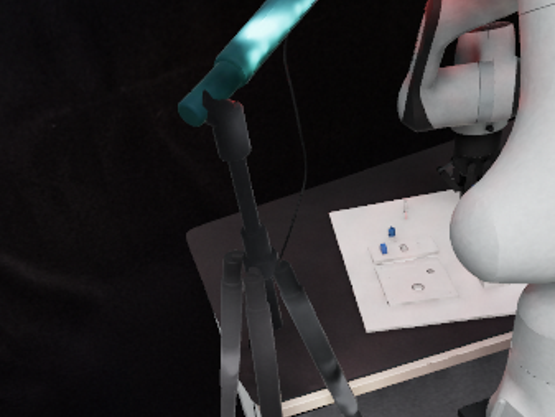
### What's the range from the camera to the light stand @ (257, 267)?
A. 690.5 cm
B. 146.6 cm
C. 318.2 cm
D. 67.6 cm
D

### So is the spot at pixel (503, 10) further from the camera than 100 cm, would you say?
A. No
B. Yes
A

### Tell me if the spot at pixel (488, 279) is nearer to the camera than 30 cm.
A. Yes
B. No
B

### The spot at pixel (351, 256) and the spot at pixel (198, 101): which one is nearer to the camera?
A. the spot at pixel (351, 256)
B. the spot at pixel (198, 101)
B

